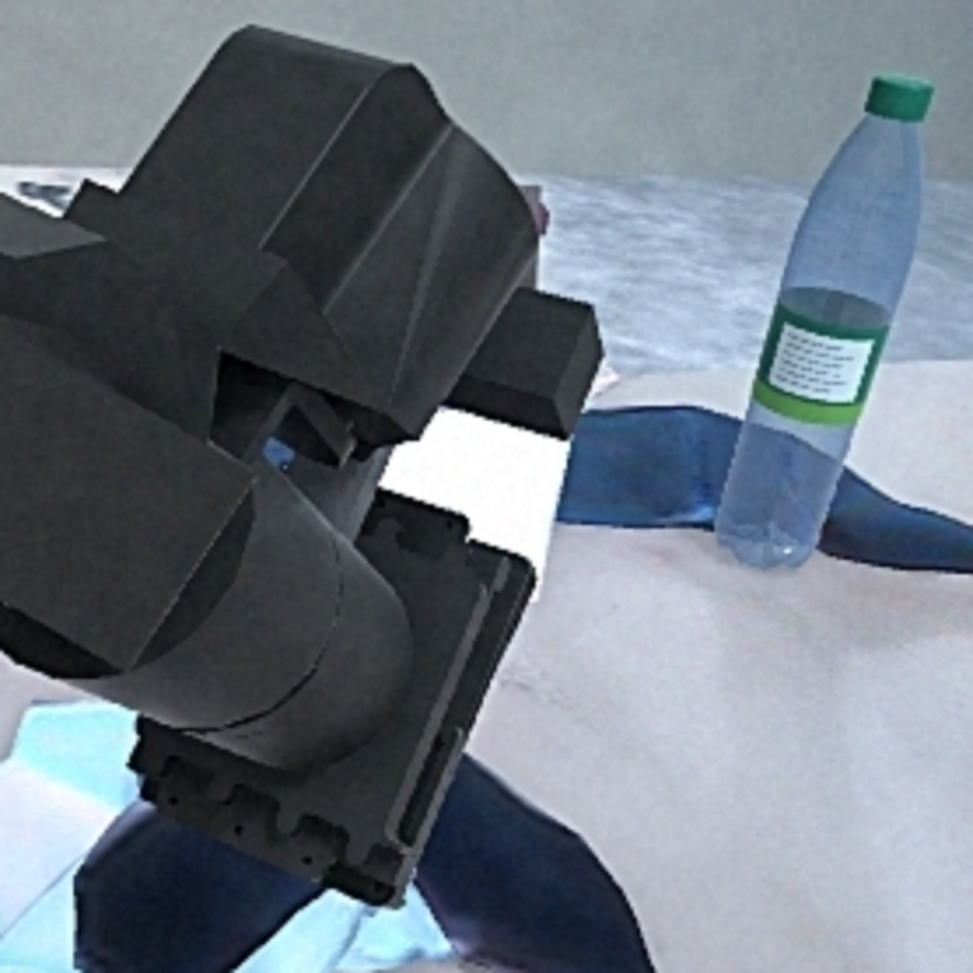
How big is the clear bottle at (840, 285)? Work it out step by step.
Real size: about 25.9 cm
Opposite edges: (749, 562), (896, 119)
Size in the image = sqrt((896 - 749)^2 + (562 - 119)^2) = 467 px
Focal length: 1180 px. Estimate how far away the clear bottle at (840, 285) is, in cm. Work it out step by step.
Distance = focal length * real size / size in the image = 1180 * 25.9 / 467 = 65.4 cm
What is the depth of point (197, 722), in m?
0.23
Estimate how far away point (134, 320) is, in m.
0.15
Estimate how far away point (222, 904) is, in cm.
45.0
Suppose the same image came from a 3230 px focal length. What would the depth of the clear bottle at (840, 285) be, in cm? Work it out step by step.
Distance = focal length * real size / size in the image = 3230 * 25.9 / 467 = 179.1 cm
